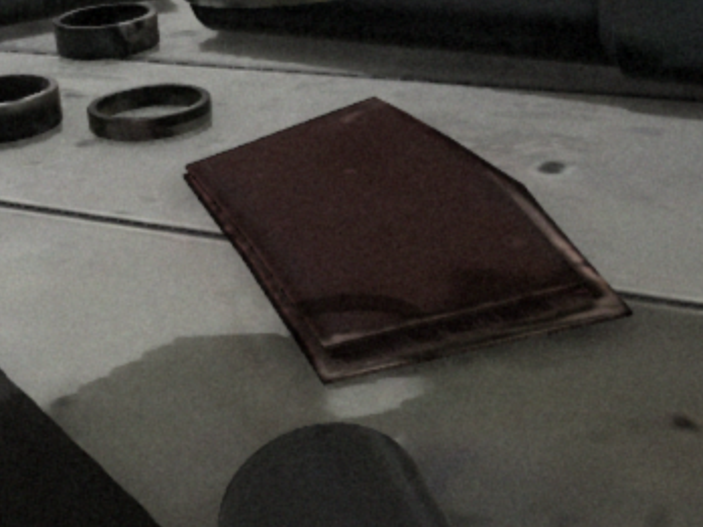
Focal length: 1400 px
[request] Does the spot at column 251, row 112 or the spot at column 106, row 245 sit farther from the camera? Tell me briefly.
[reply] It would be the spot at column 251, row 112.
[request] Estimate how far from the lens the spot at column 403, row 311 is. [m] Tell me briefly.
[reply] The depth is 0.209 m.
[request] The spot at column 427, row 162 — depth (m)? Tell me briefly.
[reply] About 0.262 m.
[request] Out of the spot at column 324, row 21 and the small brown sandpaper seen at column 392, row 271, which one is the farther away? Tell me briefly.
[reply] The spot at column 324, row 21 is the farther one.
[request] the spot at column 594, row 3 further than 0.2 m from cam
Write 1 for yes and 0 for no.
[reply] 1
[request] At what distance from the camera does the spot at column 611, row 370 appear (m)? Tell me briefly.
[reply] Maybe 0.200 m.
